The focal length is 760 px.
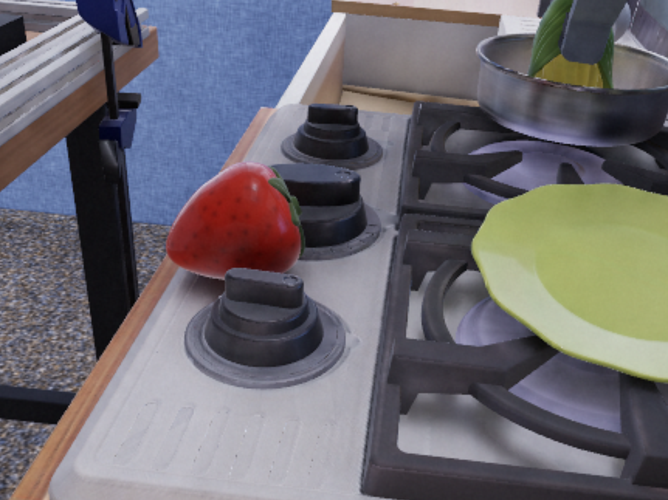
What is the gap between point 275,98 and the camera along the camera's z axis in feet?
4.067

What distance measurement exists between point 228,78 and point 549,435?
3.664 ft

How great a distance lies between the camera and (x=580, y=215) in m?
0.257

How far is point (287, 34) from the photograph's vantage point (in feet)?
3.899

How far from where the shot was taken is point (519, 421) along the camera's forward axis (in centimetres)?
19.0

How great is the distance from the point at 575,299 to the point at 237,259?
10.5 centimetres

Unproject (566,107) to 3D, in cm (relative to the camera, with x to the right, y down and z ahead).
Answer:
(10.1, -6.2, 33.0)

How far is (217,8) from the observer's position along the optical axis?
1.183m

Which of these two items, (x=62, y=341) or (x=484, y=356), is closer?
(x=484, y=356)

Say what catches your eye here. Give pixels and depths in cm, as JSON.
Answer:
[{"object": "silver pot", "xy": [523, 98], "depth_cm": 33.9}, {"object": "red strawberry", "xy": [219, 240], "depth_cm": 24.3}, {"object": "stove knob", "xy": [343, 138], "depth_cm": 35.7}]

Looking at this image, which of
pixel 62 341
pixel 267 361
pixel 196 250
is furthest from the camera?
pixel 62 341

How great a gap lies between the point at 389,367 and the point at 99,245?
0.511 metres

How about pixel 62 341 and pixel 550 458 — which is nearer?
pixel 550 458

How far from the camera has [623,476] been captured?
181 millimetres

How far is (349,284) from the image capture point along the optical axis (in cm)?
26.6

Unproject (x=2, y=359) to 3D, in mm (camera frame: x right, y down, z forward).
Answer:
(-461, 154, 1078)

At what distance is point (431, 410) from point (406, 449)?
0.017m

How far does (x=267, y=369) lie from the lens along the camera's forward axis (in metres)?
0.219
